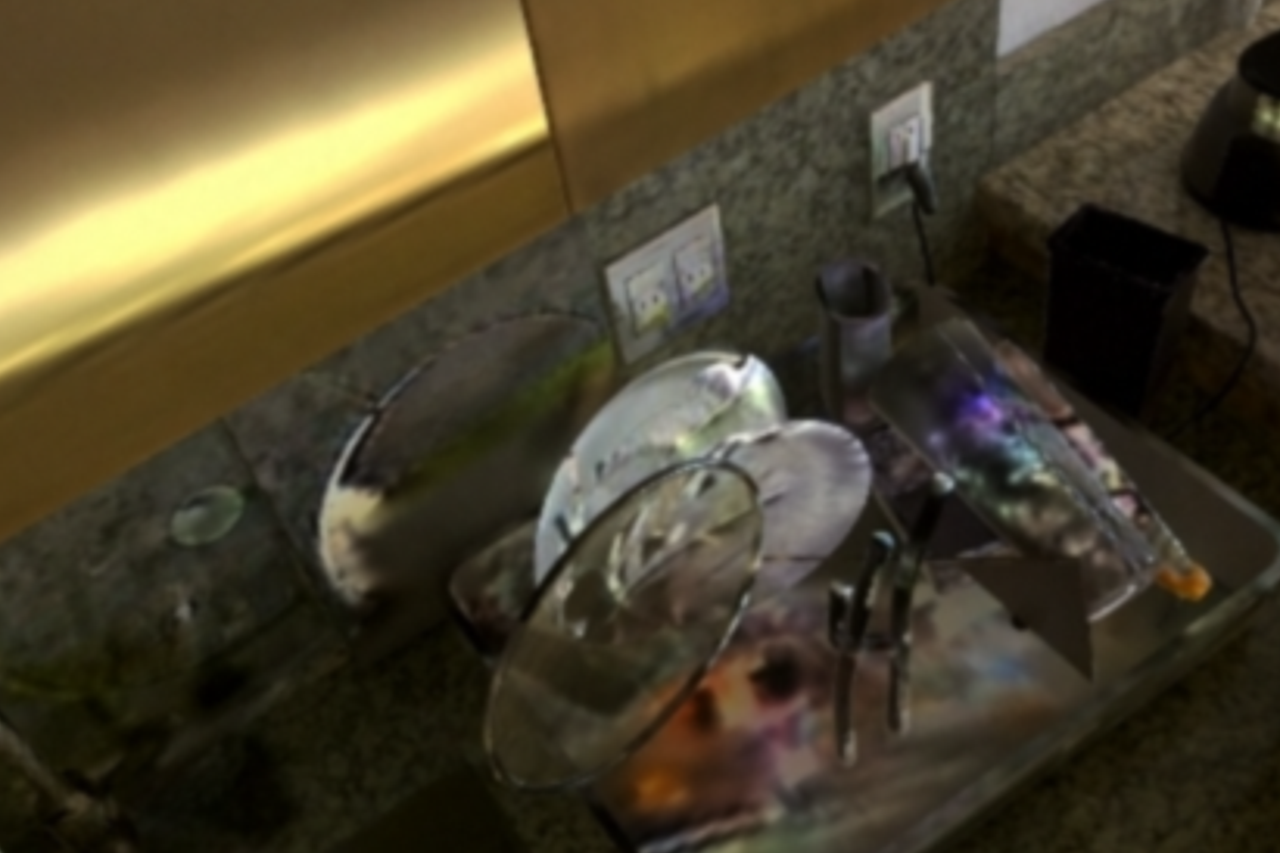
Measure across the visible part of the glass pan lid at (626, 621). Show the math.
Actual size ~ 23.0 cm
Edges: (515, 790), (732, 463)
Size in pixels = sqrt((732 - 515)**2 + (790 - 463)**2) = 392 px
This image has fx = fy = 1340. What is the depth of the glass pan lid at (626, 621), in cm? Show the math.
Distance from the camera = focal length * actual size / size in pixels = 1340 * 23.0 / 392 = 78.6 cm
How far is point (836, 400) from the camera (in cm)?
114.1
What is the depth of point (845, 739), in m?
0.97
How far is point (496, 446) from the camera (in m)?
1.07
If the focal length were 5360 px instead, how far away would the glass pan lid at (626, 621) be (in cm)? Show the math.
Distance from the camera = focal length * actual size / size in pixels = 5360 * 23.0 / 392 = 314.5 cm
